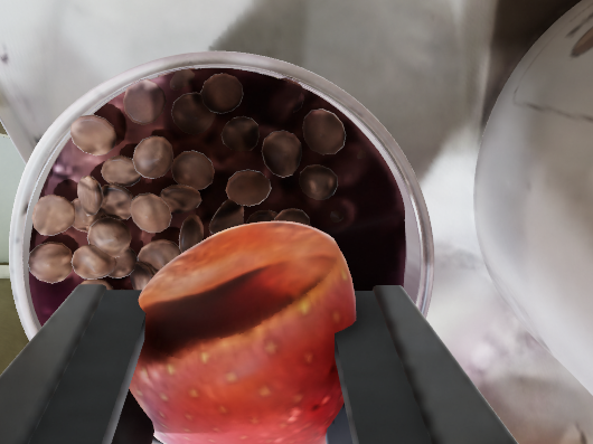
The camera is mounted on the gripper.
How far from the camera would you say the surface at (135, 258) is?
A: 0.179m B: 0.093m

A

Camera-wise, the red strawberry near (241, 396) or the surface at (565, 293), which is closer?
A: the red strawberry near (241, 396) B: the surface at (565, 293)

A

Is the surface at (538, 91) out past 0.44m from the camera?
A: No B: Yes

A

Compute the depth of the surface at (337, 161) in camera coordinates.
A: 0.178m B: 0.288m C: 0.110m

A

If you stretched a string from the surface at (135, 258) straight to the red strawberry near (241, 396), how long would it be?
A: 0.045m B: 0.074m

B

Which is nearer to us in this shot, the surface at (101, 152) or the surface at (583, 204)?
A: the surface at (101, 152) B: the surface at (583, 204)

A

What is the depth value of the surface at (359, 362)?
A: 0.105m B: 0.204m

A

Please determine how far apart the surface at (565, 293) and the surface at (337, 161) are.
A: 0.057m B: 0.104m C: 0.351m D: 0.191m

B

